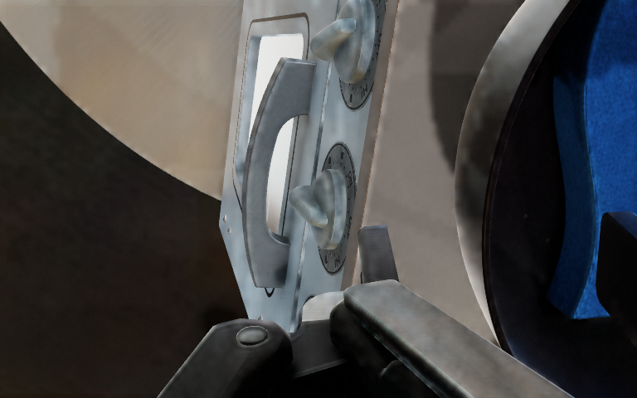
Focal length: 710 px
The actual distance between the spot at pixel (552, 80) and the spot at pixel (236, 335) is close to 165 millimeters.
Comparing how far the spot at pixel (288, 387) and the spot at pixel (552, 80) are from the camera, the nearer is the spot at pixel (288, 387).
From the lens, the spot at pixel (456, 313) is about 291 millimeters away.
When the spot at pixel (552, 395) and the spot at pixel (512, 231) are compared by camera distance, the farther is the spot at pixel (512, 231).
